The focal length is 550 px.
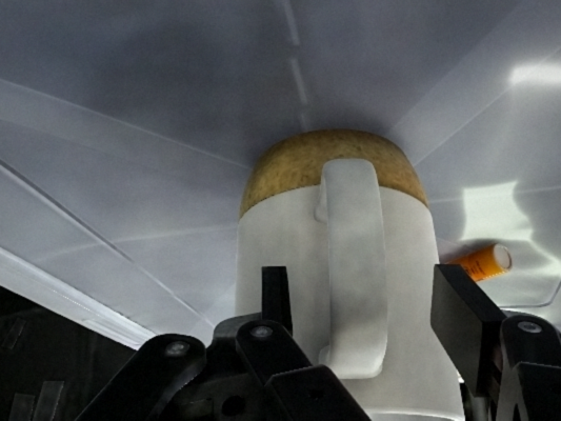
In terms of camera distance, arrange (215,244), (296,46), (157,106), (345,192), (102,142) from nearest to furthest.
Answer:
(345,192) → (296,46) → (157,106) → (102,142) → (215,244)

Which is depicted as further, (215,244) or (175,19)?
(215,244)

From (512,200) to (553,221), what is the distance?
43 mm

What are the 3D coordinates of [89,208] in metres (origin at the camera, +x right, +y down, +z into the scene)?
(-0.104, -0.001, 0.298)

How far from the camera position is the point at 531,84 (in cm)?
21.1

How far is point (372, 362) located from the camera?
16.2 cm

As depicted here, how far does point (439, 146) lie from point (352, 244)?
0.364ft

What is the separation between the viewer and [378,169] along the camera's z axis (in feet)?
0.726

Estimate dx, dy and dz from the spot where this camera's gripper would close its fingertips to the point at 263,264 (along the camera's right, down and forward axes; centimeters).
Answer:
(-3.0, -0.5, 3.9)

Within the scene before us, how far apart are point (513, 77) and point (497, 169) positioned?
0.068 metres

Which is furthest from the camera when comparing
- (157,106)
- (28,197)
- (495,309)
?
(28,197)

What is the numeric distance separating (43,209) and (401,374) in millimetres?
210

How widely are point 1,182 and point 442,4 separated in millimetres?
217

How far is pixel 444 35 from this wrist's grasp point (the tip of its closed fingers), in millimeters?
92

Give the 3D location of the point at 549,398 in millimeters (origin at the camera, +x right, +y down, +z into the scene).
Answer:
(45, 32, 95)

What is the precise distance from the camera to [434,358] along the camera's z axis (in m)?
0.193

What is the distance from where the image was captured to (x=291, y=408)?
9.2 centimetres

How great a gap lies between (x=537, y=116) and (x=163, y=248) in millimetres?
222

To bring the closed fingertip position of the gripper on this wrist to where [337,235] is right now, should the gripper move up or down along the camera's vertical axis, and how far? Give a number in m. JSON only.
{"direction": "up", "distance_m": 0.018}

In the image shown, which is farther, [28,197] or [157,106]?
[28,197]

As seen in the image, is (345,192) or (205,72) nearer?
(345,192)

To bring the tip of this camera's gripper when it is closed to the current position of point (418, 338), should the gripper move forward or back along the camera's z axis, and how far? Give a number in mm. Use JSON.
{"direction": "forward", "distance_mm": 19}

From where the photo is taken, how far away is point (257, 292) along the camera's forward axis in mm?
209

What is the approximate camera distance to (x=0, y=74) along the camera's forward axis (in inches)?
7.81

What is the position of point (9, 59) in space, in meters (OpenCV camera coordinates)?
(-0.096, -0.053, 0.192)

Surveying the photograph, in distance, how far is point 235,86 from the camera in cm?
21.2

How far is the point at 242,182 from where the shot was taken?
27.5 cm
